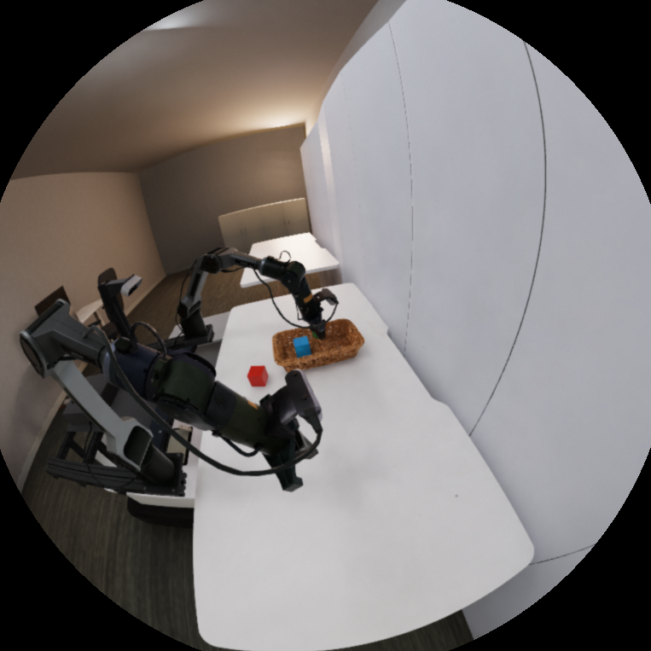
Input: Looking at this photo, what's the depth of the spot at pixel (184, 505)?
A) 0.758 m
B) 0.227 m
C) 0.339 m
D) 0.507 m
Output: A
Input: Distance of the spot at pixel (562, 306) from the lens?
A) 0.051 m
B) 0.025 m
C) 0.105 m
D) 0.216 m
Output: D
Input: depth from camera for the spot at pixel (287, 586)
A) 0.252 m
B) 0.426 m
Output: A
Input: distance from camera to the spot at pixel (295, 515)?
A) 0.390 m
B) 0.246 m
Output: A
